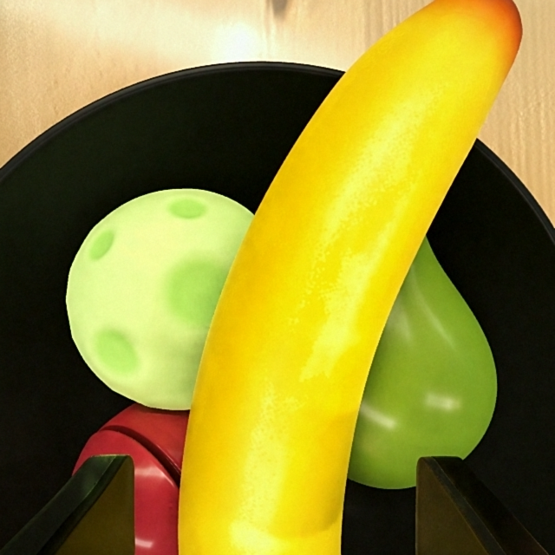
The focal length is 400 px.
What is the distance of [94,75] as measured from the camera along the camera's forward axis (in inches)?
6.18

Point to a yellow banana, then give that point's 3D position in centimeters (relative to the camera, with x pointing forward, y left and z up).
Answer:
(279, 486), at (6.8, 0.0, -3.5)

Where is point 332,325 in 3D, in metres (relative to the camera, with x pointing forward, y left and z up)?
(0.066, -0.009, -0.008)

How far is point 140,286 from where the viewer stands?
91 millimetres

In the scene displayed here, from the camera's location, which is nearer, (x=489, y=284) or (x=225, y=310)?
(x=225, y=310)

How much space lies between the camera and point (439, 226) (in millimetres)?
130

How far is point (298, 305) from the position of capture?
0.07m

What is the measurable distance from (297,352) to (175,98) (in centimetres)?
7.2

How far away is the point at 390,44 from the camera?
0.07 meters

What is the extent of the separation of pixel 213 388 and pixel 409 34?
0.07 metres

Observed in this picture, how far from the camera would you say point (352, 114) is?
2.78 inches

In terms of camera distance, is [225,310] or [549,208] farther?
[549,208]

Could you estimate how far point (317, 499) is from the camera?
72mm

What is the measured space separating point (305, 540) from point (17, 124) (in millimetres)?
169

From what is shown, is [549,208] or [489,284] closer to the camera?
[489,284]

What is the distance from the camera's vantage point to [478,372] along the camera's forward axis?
100 mm

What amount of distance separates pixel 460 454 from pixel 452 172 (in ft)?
0.23

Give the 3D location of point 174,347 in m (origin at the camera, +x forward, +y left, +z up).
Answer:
(0.092, 0.023, -0.016)
